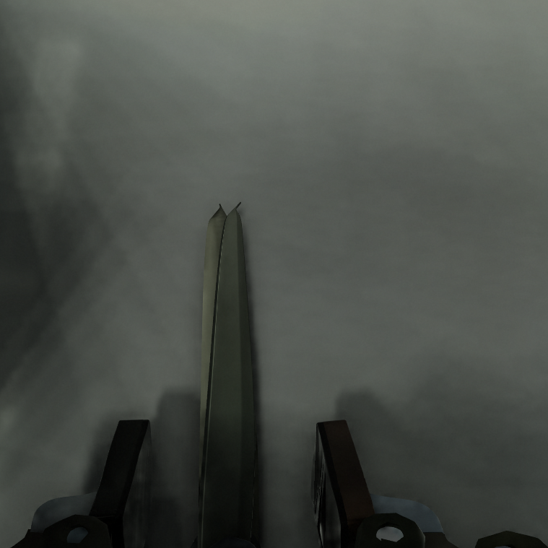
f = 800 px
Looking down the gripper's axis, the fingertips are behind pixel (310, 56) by 8.7 cm.
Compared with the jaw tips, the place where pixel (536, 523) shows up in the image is lower.
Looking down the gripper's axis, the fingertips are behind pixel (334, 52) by 8.8 cm.
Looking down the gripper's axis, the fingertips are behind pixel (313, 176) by 6.0 cm.
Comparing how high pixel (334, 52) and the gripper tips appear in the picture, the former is higher.
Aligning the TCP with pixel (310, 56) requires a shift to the right.
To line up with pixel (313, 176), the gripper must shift right.
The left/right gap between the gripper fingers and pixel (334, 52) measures 3.1 cm to the right.
